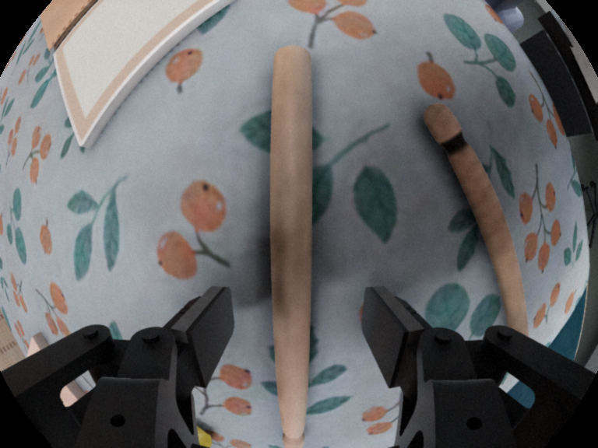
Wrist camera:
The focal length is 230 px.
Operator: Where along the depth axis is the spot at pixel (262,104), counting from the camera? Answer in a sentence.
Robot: The z-distance from the camera to the spot at pixel (262,104) is 93mm.
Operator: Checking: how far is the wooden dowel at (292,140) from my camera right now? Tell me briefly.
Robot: The camera depth at the wooden dowel at (292,140) is 80mm.
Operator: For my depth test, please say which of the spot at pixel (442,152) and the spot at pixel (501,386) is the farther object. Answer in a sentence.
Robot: Of the spot at pixel (442,152) and the spot at pixel (501,386), the camera is farther from the spot at pixel (501,386).
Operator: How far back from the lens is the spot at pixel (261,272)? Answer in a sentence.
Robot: The camera is separated from the spot at pixel (261,272) by 102mm.
